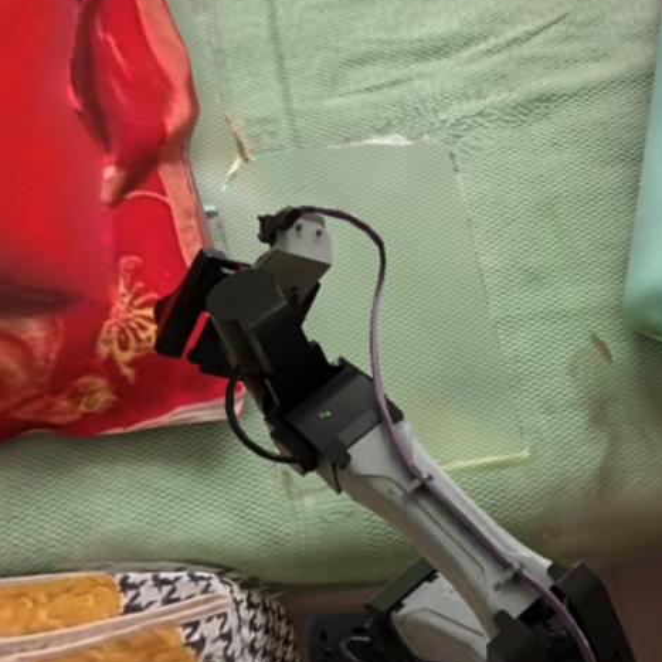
[request] Is the surface at (484, 641) in excess of 0.8 m from the lens? True or false?
[reply] true
[request] I want the one farther from the camera, the surface at (363, 410) or the surface at (634, 305).
[reply] the surface at (634, 305)
[request] Tell me the distance from the viewpoint to the surface at (396, 433). [m]
[reply] 1.13 m
[request] Tell me the distance from the viewpoint to the surface at (38, 275). [m]
[reply] 1.50 m
[request] Give me the depth of the surface at (163, 12). [m]
[reply] 1.69 m
[request] How far is the surface at (207, 357) from where the picture was taken? [m]
[reply] 1.29 m
[request] How much is the distance from the surface at (634, 305) to the surface at (207, 357)? [m]
[reply] 0.50 m
